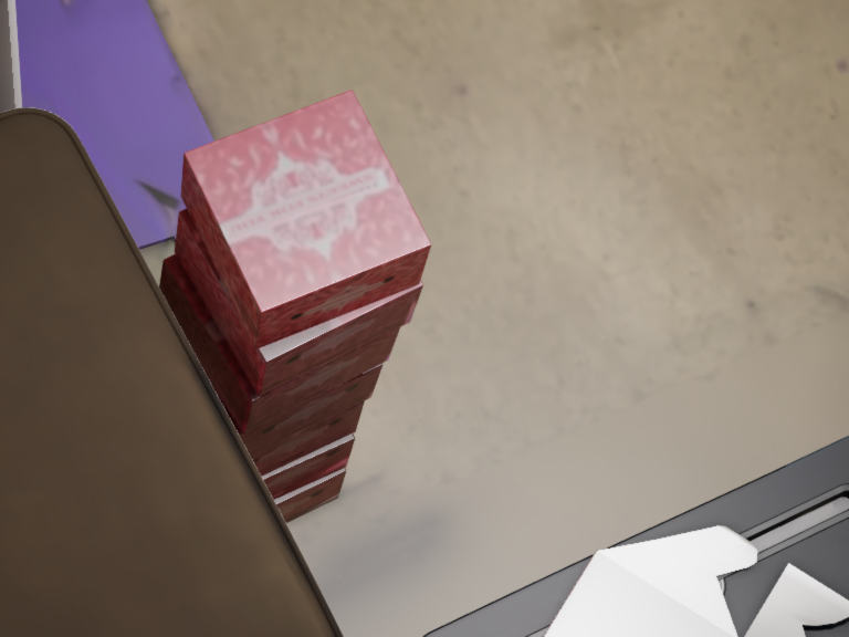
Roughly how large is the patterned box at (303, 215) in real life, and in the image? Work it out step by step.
True span ≈ 15.7 cm
Opposite edges: (266, 121), (343, 313)
Span in pixels = √((343 − 266)² + (313 − 121)²) = 207 px
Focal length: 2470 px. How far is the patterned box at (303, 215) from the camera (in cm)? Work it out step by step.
Depth = focal length × true span ÷ span in pixels = 2470 × 15.7 ÷ 207 = 187.3 cm
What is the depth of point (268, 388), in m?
1.939
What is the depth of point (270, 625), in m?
1.787
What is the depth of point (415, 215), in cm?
185.3
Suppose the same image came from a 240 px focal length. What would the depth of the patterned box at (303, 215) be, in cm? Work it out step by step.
Depth = focal length × true span ÷ span in pixels = 240 × 15.7 ÷ 207 = 18.2 cm
